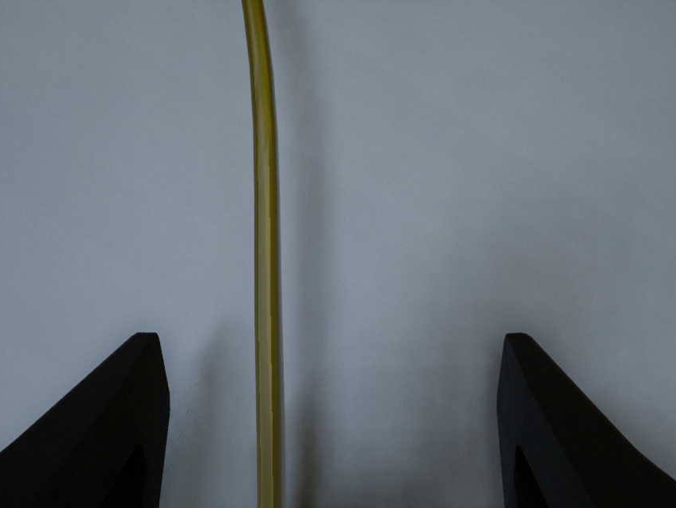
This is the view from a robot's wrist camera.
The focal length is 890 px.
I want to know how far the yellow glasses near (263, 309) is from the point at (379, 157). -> Roughly 4.6 centimeters.
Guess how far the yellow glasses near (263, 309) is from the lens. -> Roughly 11.5 centimeters.
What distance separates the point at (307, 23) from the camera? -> Roughly 15.2 centimeters.
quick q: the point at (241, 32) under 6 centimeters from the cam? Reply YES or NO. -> NO.
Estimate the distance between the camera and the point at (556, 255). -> Roughly 14.8 centimeters.
